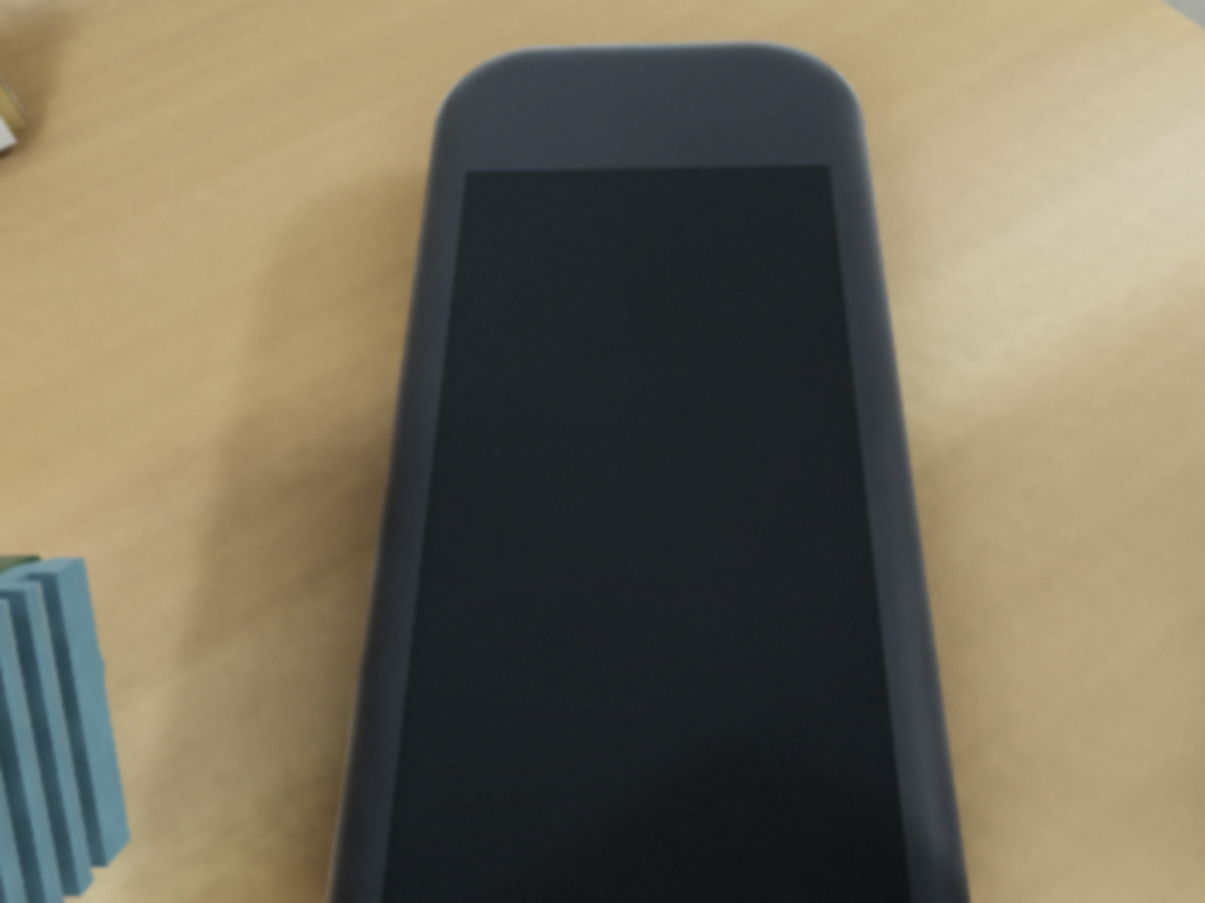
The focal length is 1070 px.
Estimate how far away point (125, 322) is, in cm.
16.5
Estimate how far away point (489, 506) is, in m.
0.117
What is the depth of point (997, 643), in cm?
13.5
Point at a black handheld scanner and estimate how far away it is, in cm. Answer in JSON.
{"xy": [535, 837], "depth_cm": 10.0}
